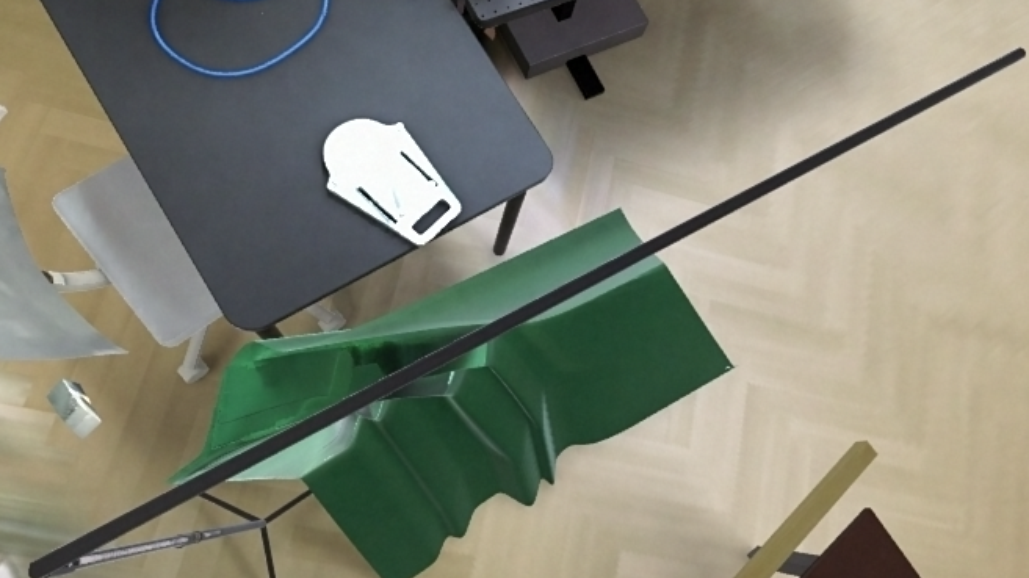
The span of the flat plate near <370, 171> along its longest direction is 0.28 meters.
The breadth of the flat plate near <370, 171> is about 0.17 meters.
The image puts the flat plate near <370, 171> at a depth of 1.48 meters.
